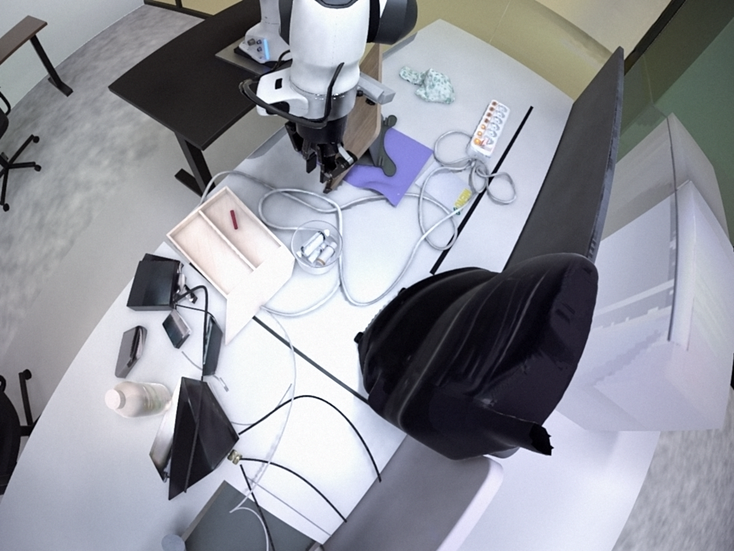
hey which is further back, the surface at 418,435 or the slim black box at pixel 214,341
the slim black box at pixel 214,341
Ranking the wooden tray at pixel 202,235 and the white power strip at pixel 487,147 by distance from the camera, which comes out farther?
the white power strip
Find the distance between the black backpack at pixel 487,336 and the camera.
15.8 inches
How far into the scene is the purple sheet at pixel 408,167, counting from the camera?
36.9 inches
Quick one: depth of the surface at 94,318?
51.2 inches
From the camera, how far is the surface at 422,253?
33.7 inches
